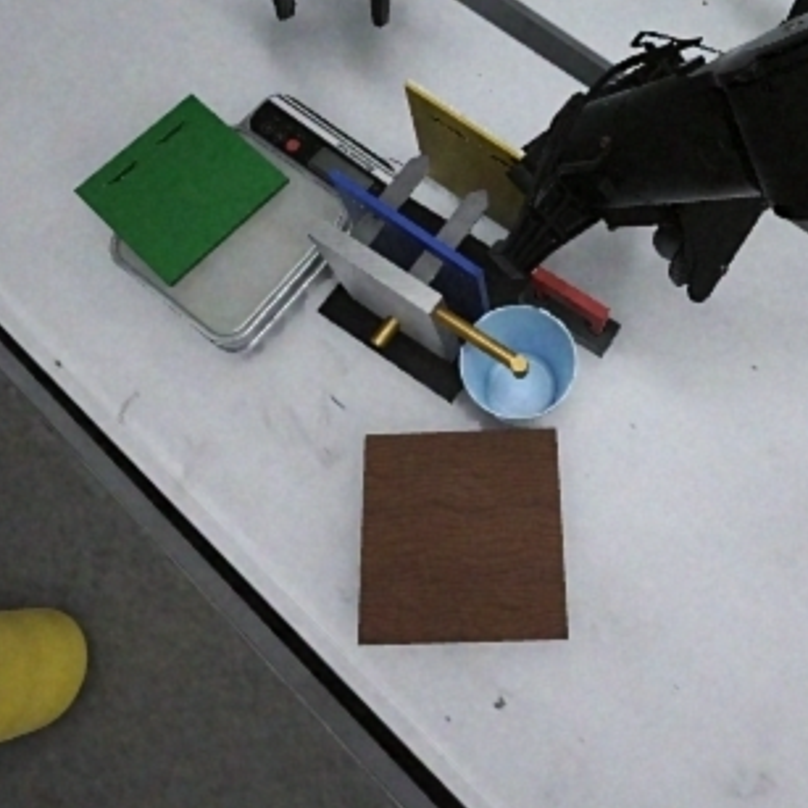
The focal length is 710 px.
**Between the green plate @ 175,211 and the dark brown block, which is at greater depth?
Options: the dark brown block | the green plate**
the green plate

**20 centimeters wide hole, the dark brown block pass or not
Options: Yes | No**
Yes

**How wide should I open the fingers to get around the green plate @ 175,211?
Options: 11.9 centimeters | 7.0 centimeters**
11.9 centimeters

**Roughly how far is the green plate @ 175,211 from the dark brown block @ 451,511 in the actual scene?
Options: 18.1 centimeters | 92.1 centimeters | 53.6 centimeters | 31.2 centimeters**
31.2 centimeters

